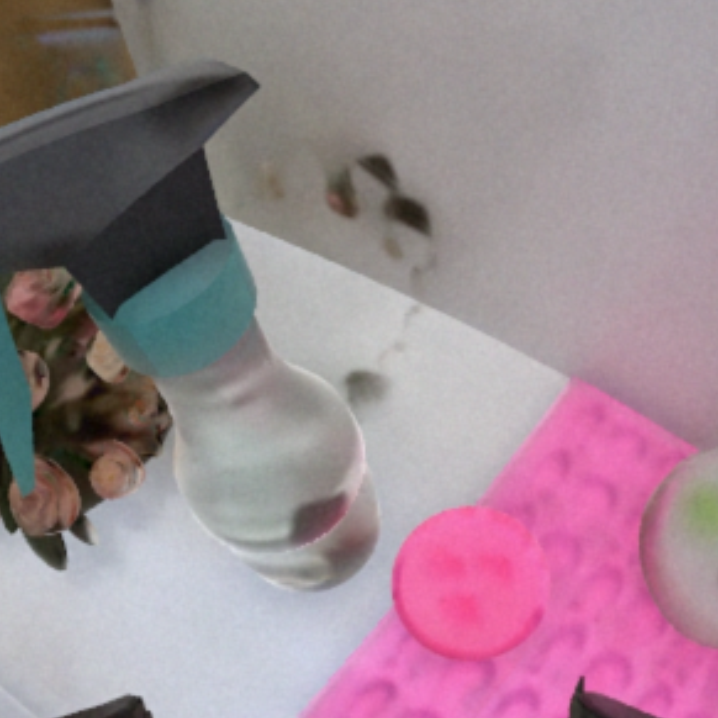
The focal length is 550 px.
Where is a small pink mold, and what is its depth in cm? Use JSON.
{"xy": [445, 566], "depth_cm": 18.4}
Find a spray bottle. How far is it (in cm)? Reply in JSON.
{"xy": [282, 460], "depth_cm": 12.6}
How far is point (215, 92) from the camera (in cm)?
6.3
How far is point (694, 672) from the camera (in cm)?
16.5
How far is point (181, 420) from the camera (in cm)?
11.2
